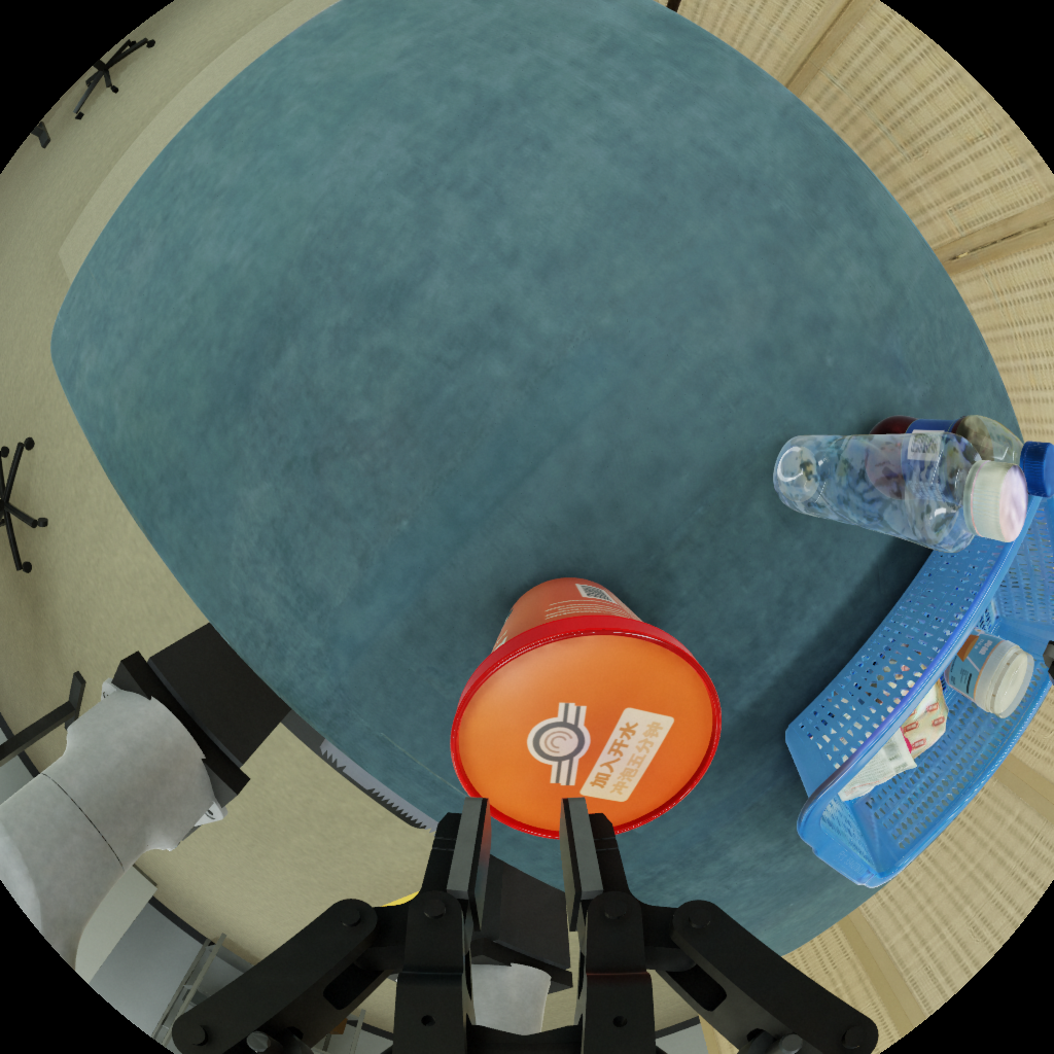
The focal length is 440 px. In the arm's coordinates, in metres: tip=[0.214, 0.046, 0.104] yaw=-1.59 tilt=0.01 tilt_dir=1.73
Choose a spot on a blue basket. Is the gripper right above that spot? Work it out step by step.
Blue basket: at (824, 817)
Going straight down, the gripper lands at: (526, 723)
Error right in the image ≈ 0.223 m
Error up in the image ≈ -0.144 m
Image right, in the arm's axes = (cos(yaw), sin(yaw)) = (cos(-1.59), sin(-1.59)) = (-0.019, -1.000)
Image up, in the arm's axes = (-sin(yaw), cos(yaw)) = (1.000, -0.019)
Move = error right × image right + error up × image up = 0.223 × (-0.019, -1.000) + (-0.144) × (1.000, -0.019) = (-0.148, -0.220) m
Goal = tip + move = (0.214, 0.046) + (-0.148, -0.220) = (0.066, -0.174) m
Length of the move = √((-0.148)² + (-0.220)²) = 0.265 m
Lined up (within 0.02 m)? 0.265 ≥ 0.02, so no
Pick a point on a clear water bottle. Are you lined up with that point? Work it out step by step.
Clear water bottle: at (927, 470)
Going straight down, the gripper lands at: (526, 723)
Error right in the image ≈ 0.168 m
Error up in the image ≈ 0.108 m
Image right, in the arm's axes = (cos(yaw), sin(yaw)) = (cos(-1.59), sin(-1.59)) = (-0.019, -1.000)
Image up, in the arm's axes = (-sin(yaw), cos(yaw)) = (1.000, -0.019)
Move = error right × image right + error up × image up = 0.168 × (-0.019, -1.000) + 0.108 × (1.000, -0.019) = (0.105, -0.170) m
Goal = tip + move = (0.214, 0.046) + (0.105, -0.170) = (0.319, -0.124) m
Length of the move = √(0.105² + (-0.170)²) = 0.200 m
Lined up (within 0.02 m)? 0.200 ≥ 0.02, so no
